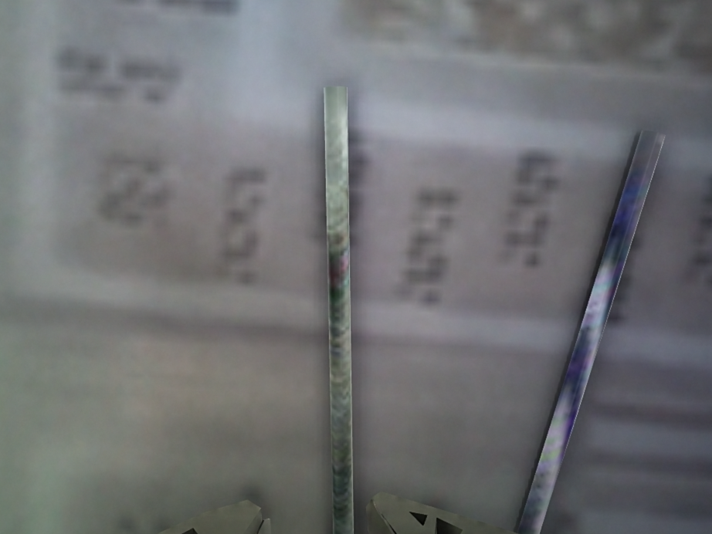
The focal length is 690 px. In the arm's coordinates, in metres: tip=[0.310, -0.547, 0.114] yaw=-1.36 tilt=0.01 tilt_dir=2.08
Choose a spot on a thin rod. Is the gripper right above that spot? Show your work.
Thin rod: pixel (339, 231)
Going straight down, the gripper lands at: (317, 442)
Error right in the picture ~ 0.006 m
Error up in the picture ~ 0.049 m
Picture right, in the arm's axes = (cos(yaw), sin(yaw)) = (cos(-1.36), sin(-1.36)) = (0.209, -0.978)
Picture up, in the arm's axes = (-sin(yaw), cos(yaw)) = (0.978, 0.209)
Move = error right * picture right + error up * picture up = 0.006 * (0.209, -0.978) + 0.049 * (0.978, 0.209) = (0.049, 0.004) m
Goal = tip + move = (0.310, -0.547) + (0.049, 0.004) = (0.359, -0.543) m
Distance to move = sqrt(0.049**2 + 0.004**2) = 0.049 m
Lined up (within 0.02 m)? 0.049 >= 0.02, so no
